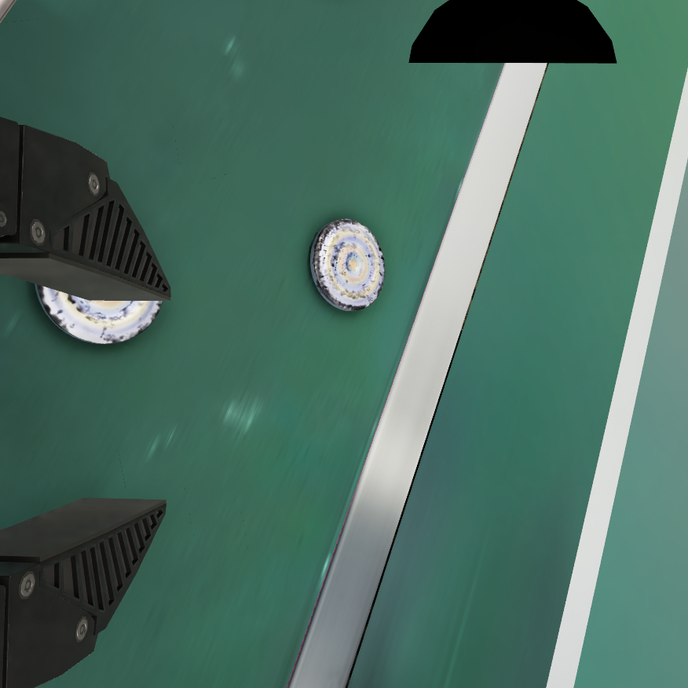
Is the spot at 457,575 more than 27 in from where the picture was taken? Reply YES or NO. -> NO
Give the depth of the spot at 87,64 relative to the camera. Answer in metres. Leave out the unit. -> 0.247
